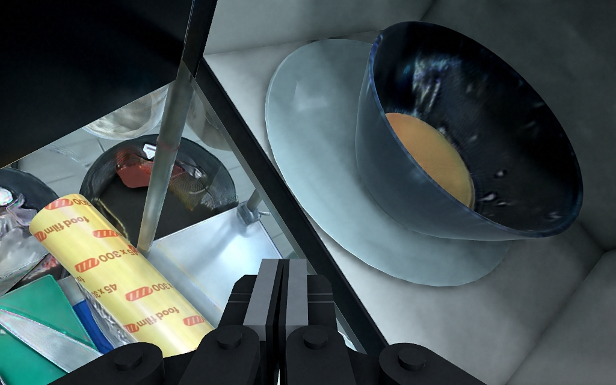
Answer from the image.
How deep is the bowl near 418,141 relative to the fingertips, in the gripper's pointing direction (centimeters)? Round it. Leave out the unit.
22
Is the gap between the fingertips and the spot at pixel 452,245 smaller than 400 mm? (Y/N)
Y
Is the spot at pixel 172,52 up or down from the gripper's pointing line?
up
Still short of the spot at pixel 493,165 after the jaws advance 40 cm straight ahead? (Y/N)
N
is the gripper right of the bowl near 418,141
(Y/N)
N
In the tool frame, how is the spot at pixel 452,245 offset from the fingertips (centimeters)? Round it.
right: 12, then down: 6, then forward: 18
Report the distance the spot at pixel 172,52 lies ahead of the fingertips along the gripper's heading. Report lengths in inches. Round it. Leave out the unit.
7
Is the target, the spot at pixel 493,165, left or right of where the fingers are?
right
